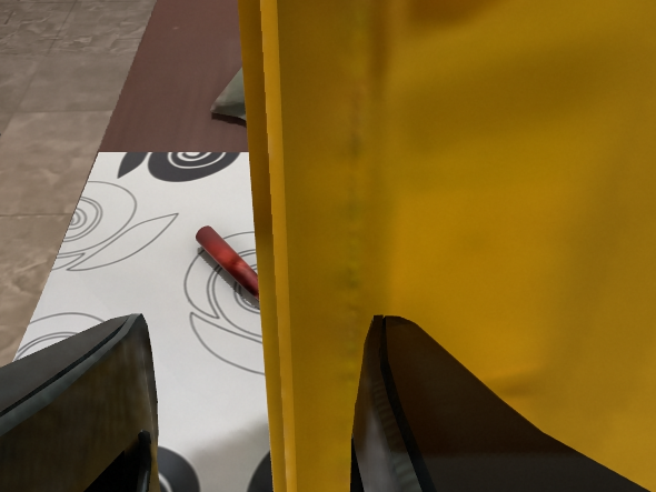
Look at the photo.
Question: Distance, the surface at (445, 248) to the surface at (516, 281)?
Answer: Looks like 0.9 centimetres.

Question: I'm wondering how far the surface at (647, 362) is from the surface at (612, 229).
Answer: Roughly 2.0 centimetres.

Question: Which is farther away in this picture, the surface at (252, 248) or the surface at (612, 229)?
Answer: The surface at (252, 248).

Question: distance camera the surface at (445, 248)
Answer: It's 8.1 centimetres away.

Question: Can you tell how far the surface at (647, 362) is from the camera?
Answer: Roughly 9.2 centimetres.

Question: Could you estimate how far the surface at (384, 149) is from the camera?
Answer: Its depth is about 7.4 centimetres.

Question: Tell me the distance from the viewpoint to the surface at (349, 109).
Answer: Its depth is about 7.1 centimetres.

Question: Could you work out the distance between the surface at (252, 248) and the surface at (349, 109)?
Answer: About 30.8 centimetres apart.

